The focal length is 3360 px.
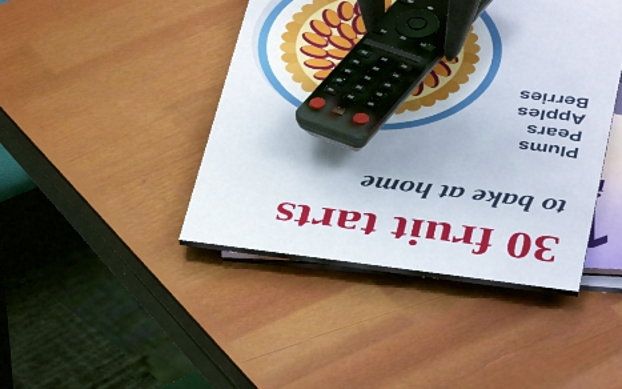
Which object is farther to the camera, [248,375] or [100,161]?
[100,161]

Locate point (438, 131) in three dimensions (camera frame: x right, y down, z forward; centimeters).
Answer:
(6.8, -3.4, 179.8)

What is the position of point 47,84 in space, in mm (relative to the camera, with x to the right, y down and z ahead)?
(-146, -61, 1861)

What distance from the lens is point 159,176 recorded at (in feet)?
5.913

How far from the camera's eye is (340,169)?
1.777 m

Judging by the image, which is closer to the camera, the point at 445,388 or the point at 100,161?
the point at 445,388

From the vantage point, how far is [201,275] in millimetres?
1744

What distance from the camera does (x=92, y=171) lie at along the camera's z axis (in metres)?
1.807

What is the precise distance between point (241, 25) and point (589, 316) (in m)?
0.301

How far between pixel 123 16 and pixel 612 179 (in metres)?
0.310

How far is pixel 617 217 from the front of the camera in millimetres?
1749

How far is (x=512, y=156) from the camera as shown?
178.1cm

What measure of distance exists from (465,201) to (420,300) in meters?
0.064

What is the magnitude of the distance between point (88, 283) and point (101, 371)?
0.296ft

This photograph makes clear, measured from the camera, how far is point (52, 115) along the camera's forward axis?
1842 mm

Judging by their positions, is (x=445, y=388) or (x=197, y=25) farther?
(x=197, y=25)

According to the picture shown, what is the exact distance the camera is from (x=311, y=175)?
5.823ft
